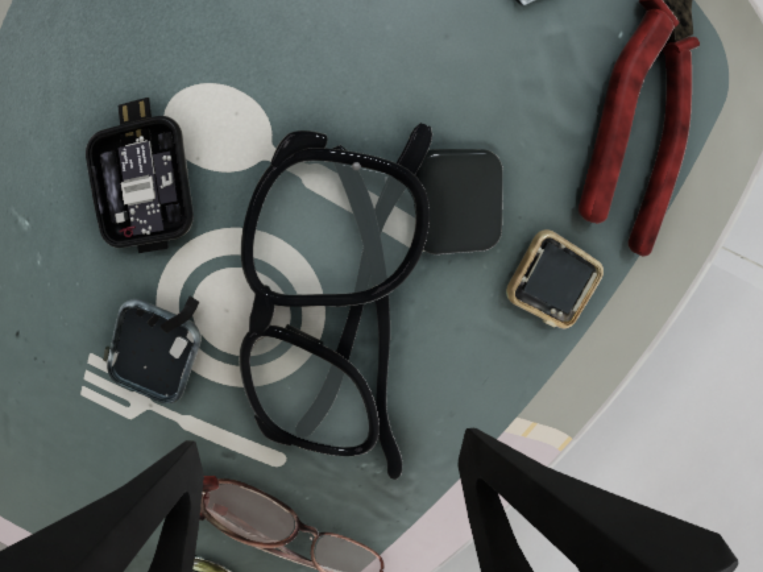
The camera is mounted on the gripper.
- Horizontal alignment with the red handled pliers requires moving which way, left or right?
- right
- How far must I push the gripper forward so the fingertips line up with the black glasses at (335,240)?
- roughly 62 millimeters
- Do we move right or left to line up with the gold watch case at (560,293)?
- right
- Gripper-to-pink glasses at (265,519) alignment offset, please.
- left by 35 millimeters; down by 103 millimeters
- left or right to line up w/ the spot at pixel (133,77)?
- left
